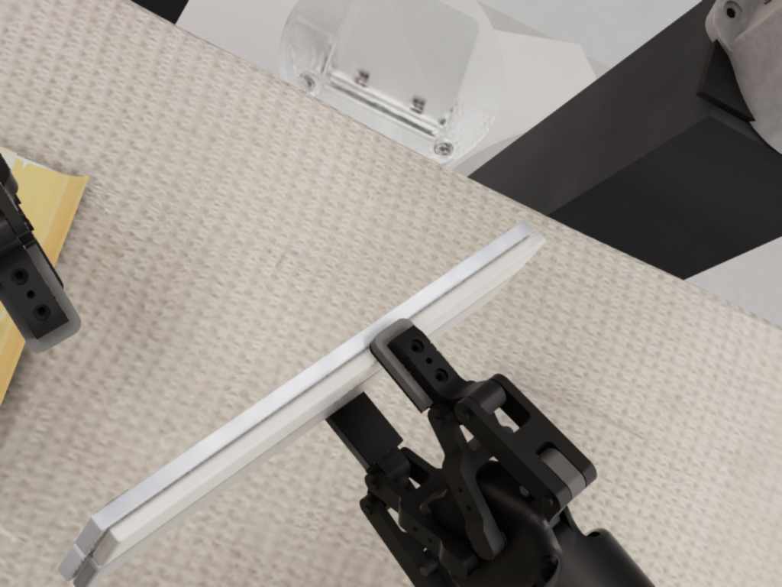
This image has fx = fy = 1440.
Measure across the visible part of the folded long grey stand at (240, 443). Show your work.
True span ≈ 26.4 cm
Endpoints: (60, 573), (534, 232)
Apparent span = √((534 − 60)² + (573 − 232)²) = 584 px
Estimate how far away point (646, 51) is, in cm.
121.9
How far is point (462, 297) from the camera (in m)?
0.64
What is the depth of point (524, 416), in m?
0.59
